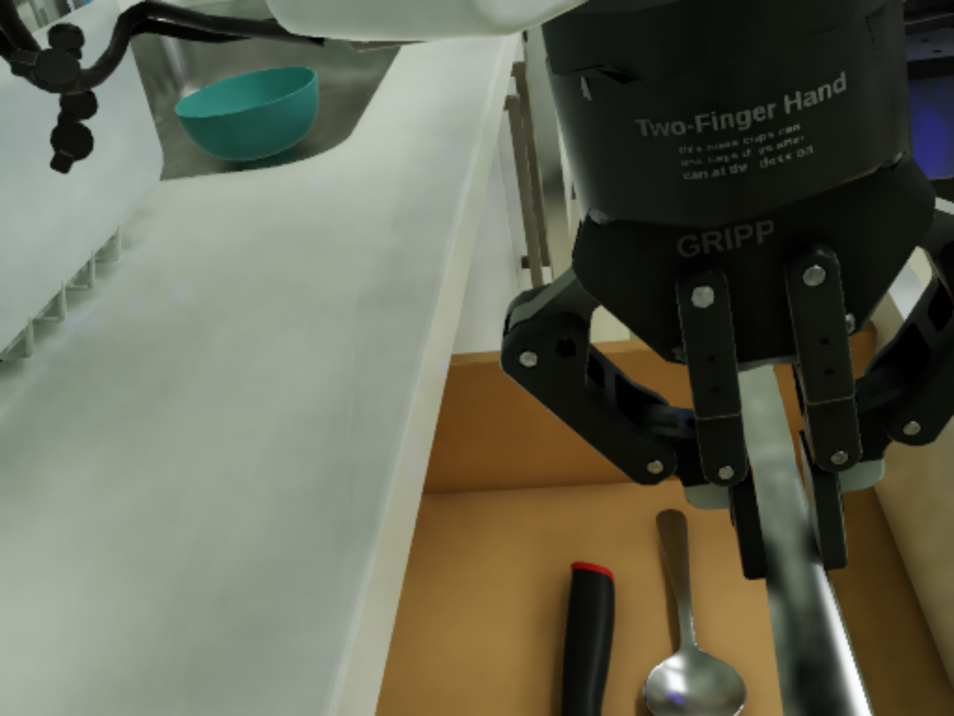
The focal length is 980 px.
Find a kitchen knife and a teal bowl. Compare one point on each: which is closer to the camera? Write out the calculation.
Kitchen knife: at (593, 601), depth ≈ 49.6 cm
Teal bowl: at (237, 120), depth ≈ 107.2 cm
Comparison: 49.6 < 107.2
Closer: kitchen knife
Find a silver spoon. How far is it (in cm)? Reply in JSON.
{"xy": [684, 679], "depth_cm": 46.3}
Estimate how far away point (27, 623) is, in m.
0.32
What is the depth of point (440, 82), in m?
0.79
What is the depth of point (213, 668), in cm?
29.3
